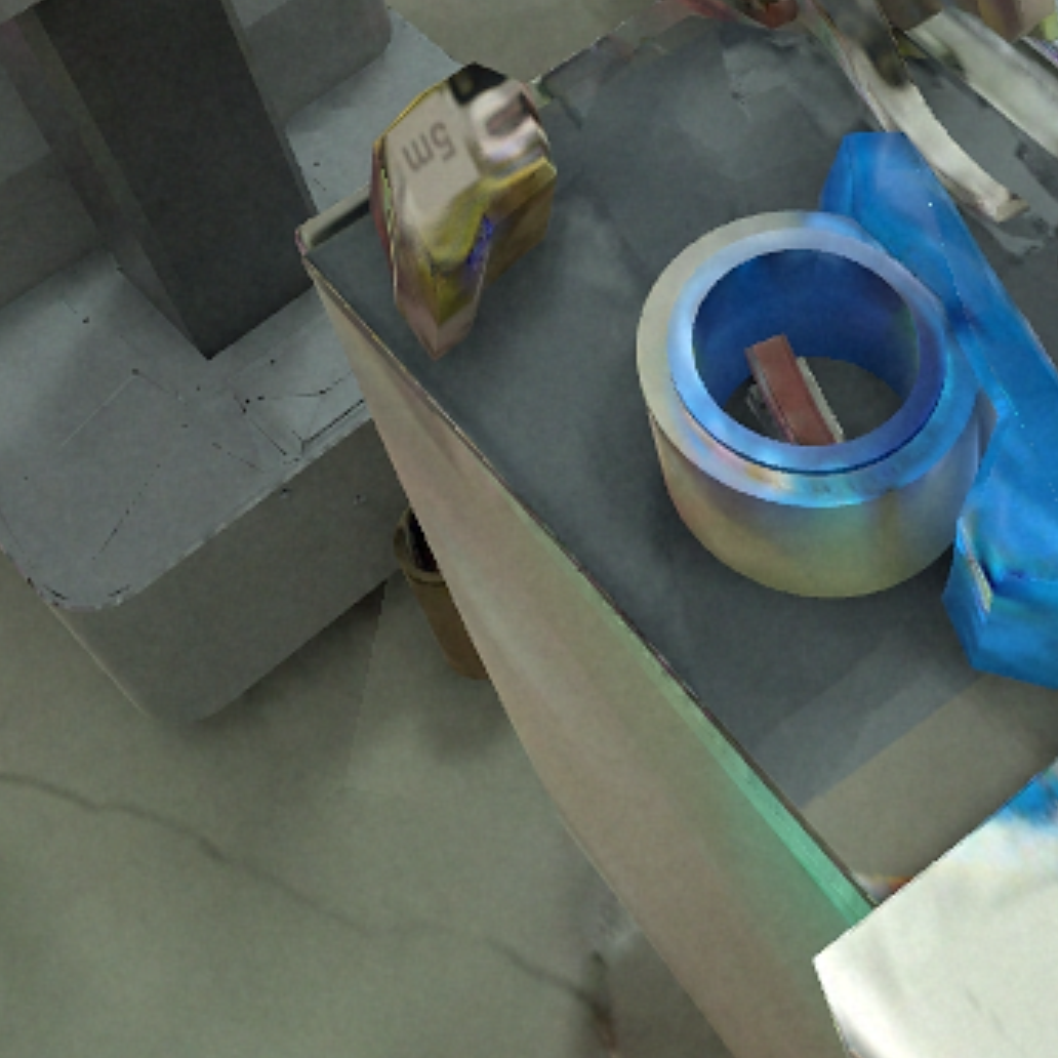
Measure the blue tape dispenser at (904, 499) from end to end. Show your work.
Real size ≈ 16.4 cm
Edges: (730, 221), (1018, 679)
Size in the image = sqrt((1018 - 730)^2 + (679 - 221)^2) = 541 px
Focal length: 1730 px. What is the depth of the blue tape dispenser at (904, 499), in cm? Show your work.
Distance from the camera = focal length * real size / size in the image = 1730 * 16.4 / 541 = 52.4 cm
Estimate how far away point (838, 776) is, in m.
0.49
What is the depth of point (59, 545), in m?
1.16
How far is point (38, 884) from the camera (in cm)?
129.0
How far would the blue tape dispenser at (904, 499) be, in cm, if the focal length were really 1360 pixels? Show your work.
Distance from the camera = focal length * real size / size in the image = 1360 * 16.4 / 541 = 41.2 cm
